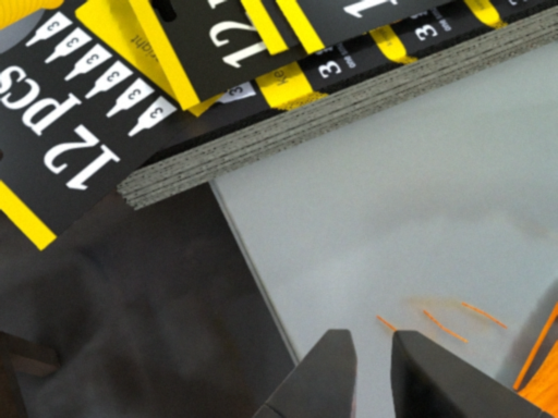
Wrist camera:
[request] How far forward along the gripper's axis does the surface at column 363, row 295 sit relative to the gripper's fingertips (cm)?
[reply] 14.4 cm.
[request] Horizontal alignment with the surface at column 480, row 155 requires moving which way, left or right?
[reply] Right.
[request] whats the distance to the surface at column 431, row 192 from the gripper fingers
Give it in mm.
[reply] 184 mm.
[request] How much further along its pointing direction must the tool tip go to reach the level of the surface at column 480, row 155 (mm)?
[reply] 191 mm.
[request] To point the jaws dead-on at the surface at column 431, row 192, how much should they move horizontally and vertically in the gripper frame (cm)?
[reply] Right by 4.8 cm and down by 1.5 cm.
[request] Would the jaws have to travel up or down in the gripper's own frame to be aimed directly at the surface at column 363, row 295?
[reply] Down.
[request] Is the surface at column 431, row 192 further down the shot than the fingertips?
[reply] No.
